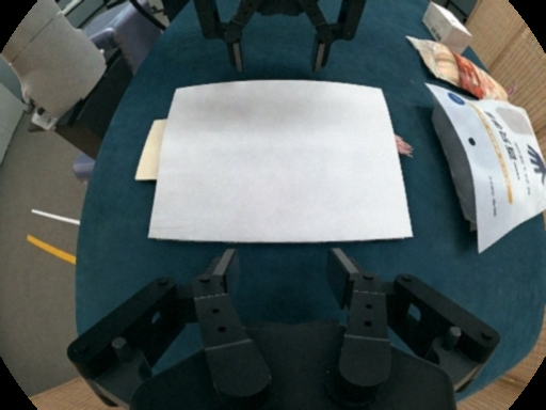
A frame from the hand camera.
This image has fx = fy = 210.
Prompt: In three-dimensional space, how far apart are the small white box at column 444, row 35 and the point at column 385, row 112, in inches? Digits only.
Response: 13.4

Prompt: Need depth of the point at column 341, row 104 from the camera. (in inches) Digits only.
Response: 6.9

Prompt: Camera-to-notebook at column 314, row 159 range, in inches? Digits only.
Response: 6.5

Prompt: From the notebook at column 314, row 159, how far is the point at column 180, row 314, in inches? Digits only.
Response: 5.5

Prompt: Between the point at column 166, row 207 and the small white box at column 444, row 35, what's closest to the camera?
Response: point at column 166, row 207

